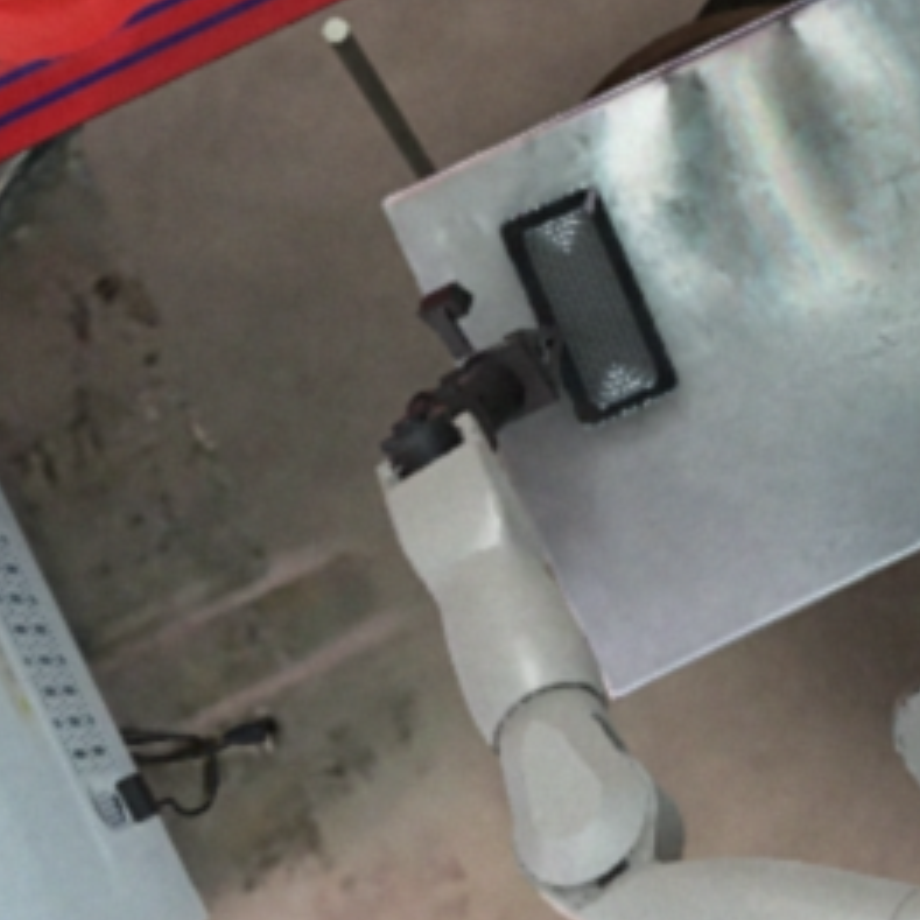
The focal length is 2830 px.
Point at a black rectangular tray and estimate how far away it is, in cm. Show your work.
Location: (596, 278)
Opposite edges: (545, 203), (632, 410)
Apparent size = √((632 − 545)² + (410 − 203)²) = 225 px
Physical size ≈ 20.9 cm
Depth = focal length × physical size ÷ apparent size = 2830 × 20.9 ÷ 225 = 262.9 cm
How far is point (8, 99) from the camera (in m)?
3.069
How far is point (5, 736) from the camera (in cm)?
286.2
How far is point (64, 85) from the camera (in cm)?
311.8
